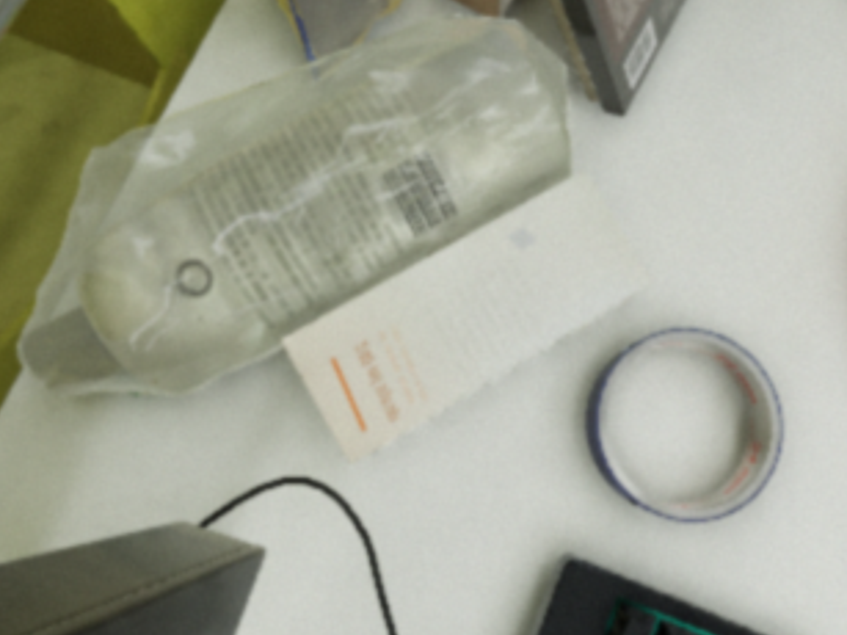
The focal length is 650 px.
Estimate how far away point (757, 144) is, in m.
0.34
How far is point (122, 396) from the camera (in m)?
0.30
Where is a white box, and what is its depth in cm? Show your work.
Pixel: (536, 274)
Edges: (315, 402), (620, 231)
Size in the image = sqrt((620 - 315)**2 + (402 - 231)**2) = 350 px
Actual size ~ 13.9 cm
Distance = focal length * actual size / size in the image = 650 * 13.9 / 350 = 25.8 cm
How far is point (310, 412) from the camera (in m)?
0.30
